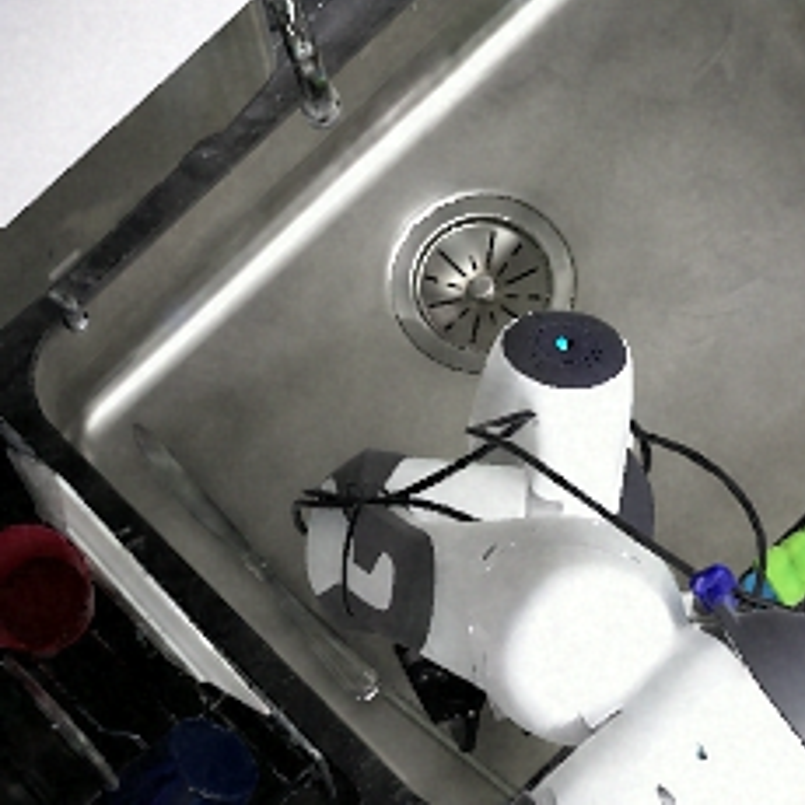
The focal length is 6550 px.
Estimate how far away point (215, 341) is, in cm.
406.1
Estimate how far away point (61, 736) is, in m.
3.722
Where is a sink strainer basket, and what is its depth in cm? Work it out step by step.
Position in the image: (498, 281)
Edge pixels: (427, 320), (531, 244)
Size in the image = √((531 - 427)² + (320 - 244)²) = 129 px
Physical size ≈ 8.1 cm
Depth = focal length · physical size / size in the image = 6550 · 8.1 / 129 = 411.3 cm
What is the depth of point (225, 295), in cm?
406.4
